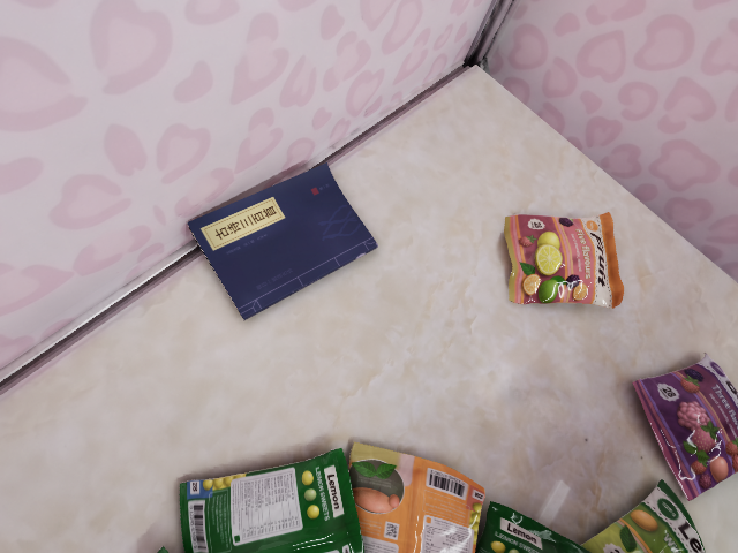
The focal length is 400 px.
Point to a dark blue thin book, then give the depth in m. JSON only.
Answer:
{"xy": [258, 233], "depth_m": 0.472}

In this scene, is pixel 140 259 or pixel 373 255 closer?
pixel 140 259

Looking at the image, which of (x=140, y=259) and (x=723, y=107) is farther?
(x=723, y=107)

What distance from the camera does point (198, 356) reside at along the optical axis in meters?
0.420

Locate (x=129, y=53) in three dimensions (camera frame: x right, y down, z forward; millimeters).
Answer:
(-162, -151, 272)

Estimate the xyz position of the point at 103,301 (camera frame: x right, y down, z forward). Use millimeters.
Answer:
(-290, 27, 438)

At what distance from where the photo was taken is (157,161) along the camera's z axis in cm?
35.8

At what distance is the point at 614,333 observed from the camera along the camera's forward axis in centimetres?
53.4

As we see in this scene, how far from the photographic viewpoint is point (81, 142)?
29.1cm

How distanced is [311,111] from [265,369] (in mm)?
304

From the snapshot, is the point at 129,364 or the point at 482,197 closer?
the point at 129,364

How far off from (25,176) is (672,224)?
2.848 ft

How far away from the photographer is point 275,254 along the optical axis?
46.6cm

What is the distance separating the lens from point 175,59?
0.985 feet

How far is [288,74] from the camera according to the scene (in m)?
0.403

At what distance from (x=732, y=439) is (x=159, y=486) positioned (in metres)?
0.631

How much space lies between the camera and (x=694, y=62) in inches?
21.27

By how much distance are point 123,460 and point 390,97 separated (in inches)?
22.25
